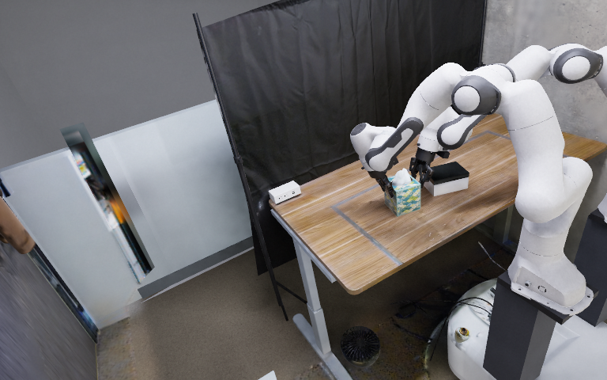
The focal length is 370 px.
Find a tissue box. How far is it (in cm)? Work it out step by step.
Location: (407, 192)
Opposite edges: (389, 208), (420, 187)
Span in the image = sqrt((420 - 389)**2 + (208 - 187)**2) = 37 px
Physical span ~ 15.8 cm
Distance from the camera = focal length * physical span / span in the image = 370 * 15.8 / 37 = 158.0 cm
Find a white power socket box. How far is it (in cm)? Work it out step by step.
Location: (277, 194)
Opposite edges: (270, 198), (299, 186)
Span in the image = sqrt((299 - 270)**2 + (198 - 186)**2) = 31 px
Physical span ~ 15.6 cm
Distance from the camera = focal length * physical span / span in the image = 370 * 15.6 / 31 = 186.2 cm
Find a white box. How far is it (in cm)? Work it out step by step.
Location: (436, 188)
Opposite edges: (426, 188), (467, 185)
Span in the image = sqrt((467 - 426)**2 + (188 - 185)**2) = 41 px
Physical span ~ 17.3 cm
Distance from the camera = focal length * physical span / span in the image = 370 * 17.3 / 41 = 156.1 cm
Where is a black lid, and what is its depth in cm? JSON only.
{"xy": [447, 172], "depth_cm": 161.1}
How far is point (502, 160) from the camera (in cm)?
177.4
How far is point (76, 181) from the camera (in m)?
2.104
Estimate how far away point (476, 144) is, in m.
1.940
